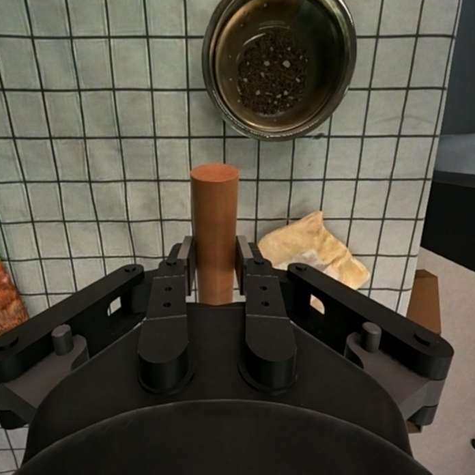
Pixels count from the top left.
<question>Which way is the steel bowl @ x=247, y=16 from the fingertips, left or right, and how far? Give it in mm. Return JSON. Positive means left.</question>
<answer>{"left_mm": -30}</answer>
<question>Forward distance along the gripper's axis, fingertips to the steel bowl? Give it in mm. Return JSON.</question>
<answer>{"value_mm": 111}</answer>
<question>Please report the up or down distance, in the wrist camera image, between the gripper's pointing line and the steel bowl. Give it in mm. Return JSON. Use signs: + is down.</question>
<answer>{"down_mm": -180}</answer>
